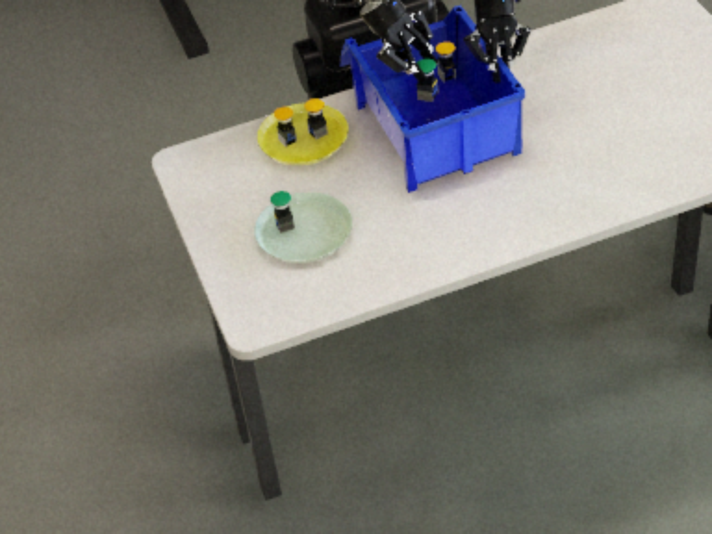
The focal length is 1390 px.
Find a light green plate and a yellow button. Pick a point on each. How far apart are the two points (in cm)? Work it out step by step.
Light green plate: at (317, 230), depth ≈ 266.4 cm
Yellow button: at (317, 130), depth ≈ 283.8 cm
Difference across the image ≈ 21.0 cm
Depth difference = 283.8 - 266.4 = 17.4 cm
Total distance = √(difference across the image² + depth difference²) = √(21.0² + 17.4²) = 27.3 cm
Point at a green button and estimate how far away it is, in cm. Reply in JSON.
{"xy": [284, 210], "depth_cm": 263.5}
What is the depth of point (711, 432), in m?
3.086
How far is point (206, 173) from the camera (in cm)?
283.4
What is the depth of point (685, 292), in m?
3.370
